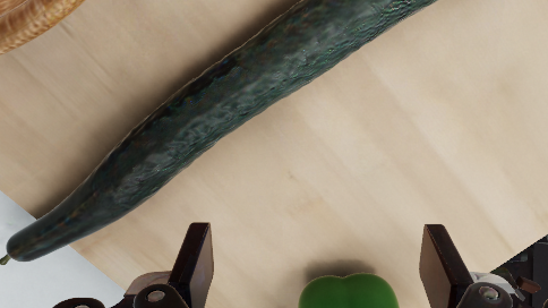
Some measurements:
Weighing the dark green cucumber at (326,14) against the point at (206,161) for camera distance, the nearer is the dark green cucumber at (326,14).
Straight-line distance, the point at (277,207) to the dark green cucumber at (326,14): 0.128 m.
In camera coordinates, the point at (168,196) has a depth of 0.311 m.
The point at (32,110) appears at a camera distance of 0.291 m.
